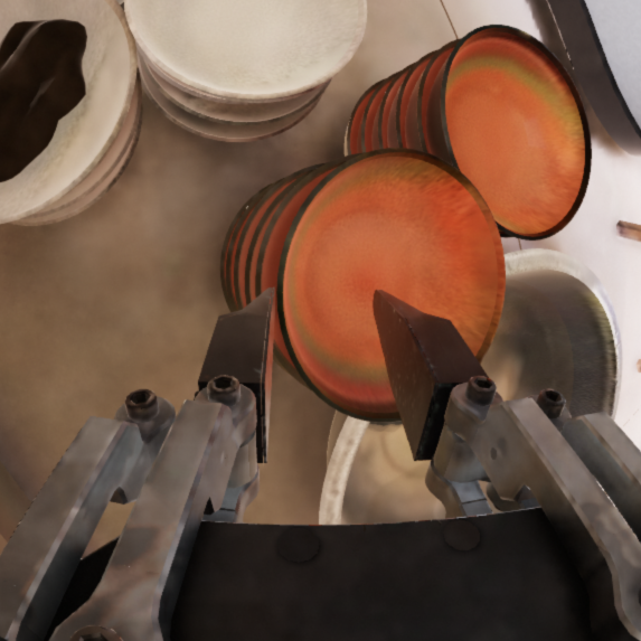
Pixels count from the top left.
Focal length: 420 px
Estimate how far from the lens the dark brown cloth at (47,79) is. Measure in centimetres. 15.2 centimeters
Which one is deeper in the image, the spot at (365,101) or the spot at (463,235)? The spot at (365,101)
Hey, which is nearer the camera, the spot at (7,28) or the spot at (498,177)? The spot at (7,28)
